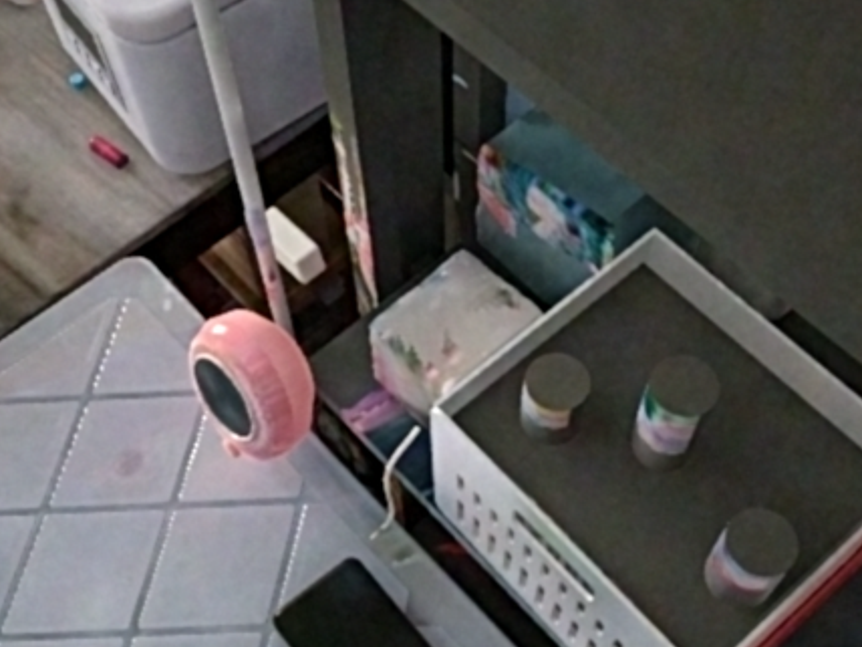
### Tell me the distance between the camera and the black rectangular slab. A rough figure will do. Tell me briefly.
87 cm, roughly.

### Tell me the distance between the camera and the white basket near x=653, y=458. A rough figure will do. Tell me briefly.
71 cm, roughly.

### How wide must the gripper open to fit around the white basket near x=653, y=458? A rough figure will do. Tell me briefly.
About 25 cm, judging by the image.

